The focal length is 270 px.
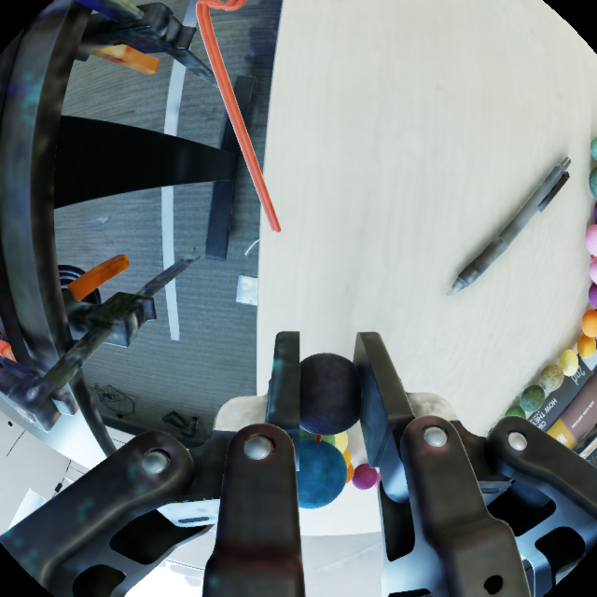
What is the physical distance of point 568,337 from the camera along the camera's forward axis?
0.163 m

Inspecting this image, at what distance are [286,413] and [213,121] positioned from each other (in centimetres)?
93.2

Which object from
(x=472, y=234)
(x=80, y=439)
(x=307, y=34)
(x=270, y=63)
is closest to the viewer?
(x=307, y=34)

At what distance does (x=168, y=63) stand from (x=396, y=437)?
1.120m

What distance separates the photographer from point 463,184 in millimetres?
118

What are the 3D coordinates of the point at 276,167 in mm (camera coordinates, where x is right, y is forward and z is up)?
(-11, 120, 64)

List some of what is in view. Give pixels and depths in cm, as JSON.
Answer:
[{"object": "pen", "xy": [548, 186], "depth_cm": 10.4}]

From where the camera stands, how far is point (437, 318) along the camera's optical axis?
15.4cm

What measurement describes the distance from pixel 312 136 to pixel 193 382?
127.1 cm

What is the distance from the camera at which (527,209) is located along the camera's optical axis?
0.372 feet

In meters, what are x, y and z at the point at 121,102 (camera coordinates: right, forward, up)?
(-0.658, 0.640, 0.731)

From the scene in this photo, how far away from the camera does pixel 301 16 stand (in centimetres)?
8.1

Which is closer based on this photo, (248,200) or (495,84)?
(495,84)

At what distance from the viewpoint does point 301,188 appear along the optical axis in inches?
4.89

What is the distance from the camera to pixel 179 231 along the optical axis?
34.11 inches

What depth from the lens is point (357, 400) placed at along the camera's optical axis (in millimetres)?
73

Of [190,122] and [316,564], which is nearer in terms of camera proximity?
[190,122]

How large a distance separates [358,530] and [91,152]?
0.658 m
